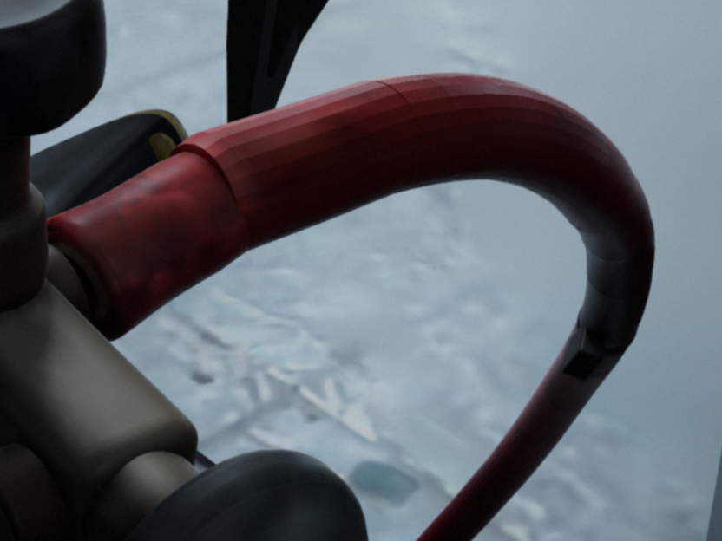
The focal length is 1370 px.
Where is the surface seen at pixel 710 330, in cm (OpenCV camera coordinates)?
(26.1, 4.5, 102.8)

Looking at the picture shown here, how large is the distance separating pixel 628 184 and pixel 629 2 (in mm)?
1336

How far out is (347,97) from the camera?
8.09 inches

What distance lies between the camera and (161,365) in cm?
99.9

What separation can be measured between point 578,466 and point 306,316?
0.835ft

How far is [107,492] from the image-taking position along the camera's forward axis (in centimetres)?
14.4

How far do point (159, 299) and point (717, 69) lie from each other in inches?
51.78

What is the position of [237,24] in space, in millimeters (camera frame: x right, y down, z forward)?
(-24, -48, 266)

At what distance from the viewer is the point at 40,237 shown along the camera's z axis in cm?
16.1

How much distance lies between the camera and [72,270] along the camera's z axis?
0.172 metres

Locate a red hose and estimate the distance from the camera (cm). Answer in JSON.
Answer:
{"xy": [557, 146], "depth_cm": 24.7}

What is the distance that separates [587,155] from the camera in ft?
0.856

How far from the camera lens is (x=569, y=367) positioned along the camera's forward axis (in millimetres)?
419

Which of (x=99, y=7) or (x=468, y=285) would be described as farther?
(x=468, y=285)

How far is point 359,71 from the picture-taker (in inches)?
56.10

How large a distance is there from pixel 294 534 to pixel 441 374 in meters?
0.855

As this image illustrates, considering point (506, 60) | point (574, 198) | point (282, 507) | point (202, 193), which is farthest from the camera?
point (506, 60)
